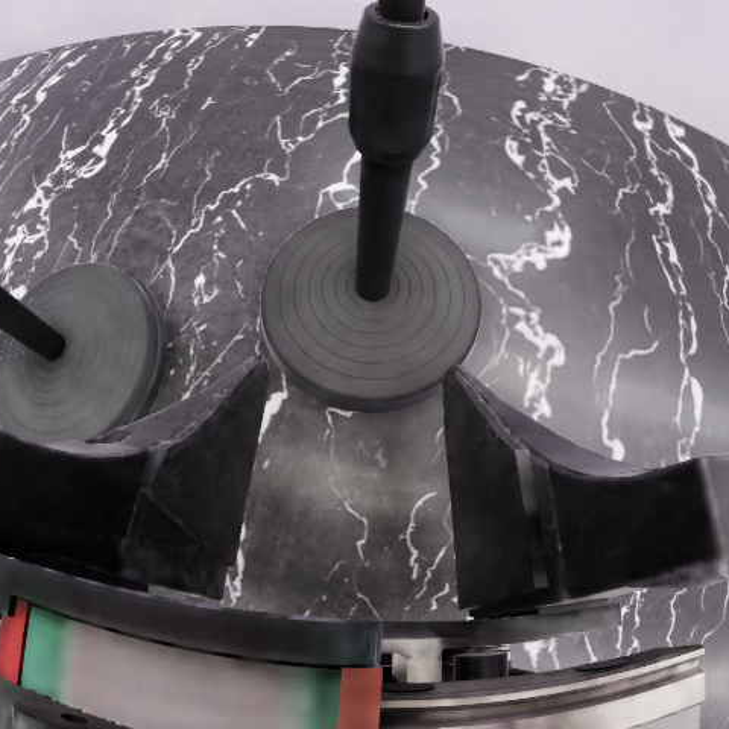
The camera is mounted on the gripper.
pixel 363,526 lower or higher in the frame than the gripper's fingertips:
lower
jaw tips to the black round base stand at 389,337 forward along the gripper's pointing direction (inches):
1.5
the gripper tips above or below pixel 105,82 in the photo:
below
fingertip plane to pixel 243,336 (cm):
4.9
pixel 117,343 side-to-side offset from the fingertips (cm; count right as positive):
-11.5
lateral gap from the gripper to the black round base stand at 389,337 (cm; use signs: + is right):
1.6
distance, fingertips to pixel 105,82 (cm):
38.0
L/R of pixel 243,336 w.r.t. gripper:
left
